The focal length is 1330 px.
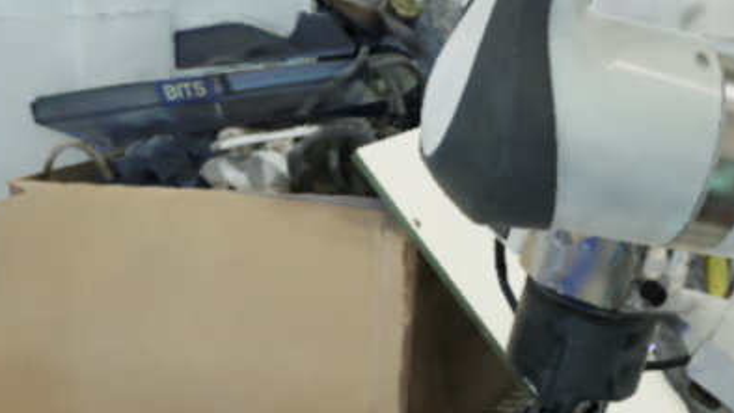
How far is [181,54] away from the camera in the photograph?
1170mm

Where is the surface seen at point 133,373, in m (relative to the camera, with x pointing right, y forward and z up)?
(-0.162, 0.916, -0.115)

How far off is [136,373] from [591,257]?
0.379 metres

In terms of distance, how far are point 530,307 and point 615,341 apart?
49 mm

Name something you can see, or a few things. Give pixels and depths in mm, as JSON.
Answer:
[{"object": "brown cardboard box", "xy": [97, 354], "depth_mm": 930}]

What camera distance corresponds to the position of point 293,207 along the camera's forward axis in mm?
903

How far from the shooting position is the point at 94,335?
93.5 cm

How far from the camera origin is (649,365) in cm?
77.7

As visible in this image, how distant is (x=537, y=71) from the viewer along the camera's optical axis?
540 millimetres

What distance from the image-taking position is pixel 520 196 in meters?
0.556

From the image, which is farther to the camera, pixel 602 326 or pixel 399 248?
pixel 399 248

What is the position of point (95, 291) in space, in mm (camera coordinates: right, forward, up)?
(-193, 943, -60)

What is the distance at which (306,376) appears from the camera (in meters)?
0.868

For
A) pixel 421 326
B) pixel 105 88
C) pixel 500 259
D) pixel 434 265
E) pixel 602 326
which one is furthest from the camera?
pixel 105 88

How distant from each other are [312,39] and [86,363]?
345 mm

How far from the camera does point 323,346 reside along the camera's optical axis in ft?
2.852

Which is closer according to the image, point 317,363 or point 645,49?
point 645,49

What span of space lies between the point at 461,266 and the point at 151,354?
0.733 ft
